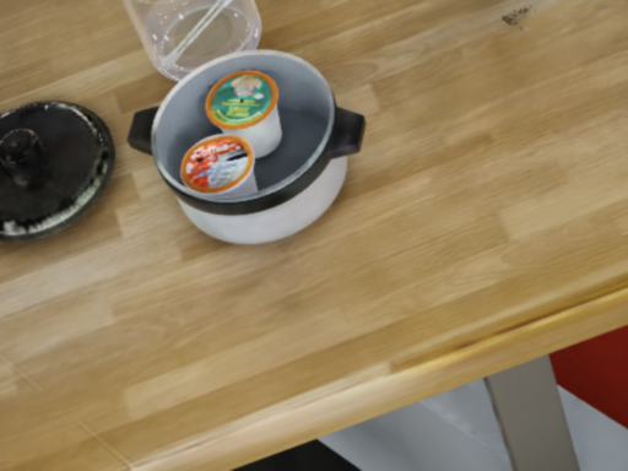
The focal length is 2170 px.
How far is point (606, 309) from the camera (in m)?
1.375
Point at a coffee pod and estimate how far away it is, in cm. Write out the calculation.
Location: (236, 106)
Edges: (221, 79), (280, 139)
Apparent size = √((280 − 221)² + (139 − 79)²) = 84 px
Actual size ≈ 5.7 cm
Distance = focal length × actual size / apparent size = 2170 × 5.7 / 84 = 147.2 cm
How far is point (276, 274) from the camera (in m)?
1.434
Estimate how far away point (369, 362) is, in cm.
137.7
